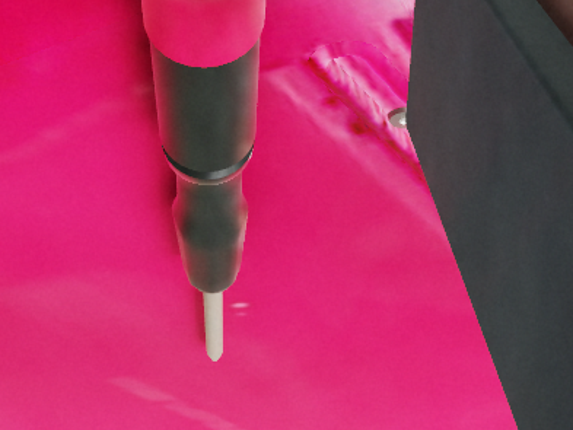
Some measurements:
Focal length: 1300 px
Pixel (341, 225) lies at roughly 0.183 m from the camera.
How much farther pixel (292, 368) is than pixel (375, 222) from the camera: 0.055 m.
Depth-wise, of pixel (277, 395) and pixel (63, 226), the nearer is pixel (63, 226).
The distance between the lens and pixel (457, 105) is 0.091 m.
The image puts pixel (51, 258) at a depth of 0.190 m.
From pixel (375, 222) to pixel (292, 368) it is 0.063 m.
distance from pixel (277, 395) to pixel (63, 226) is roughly 0.085 m
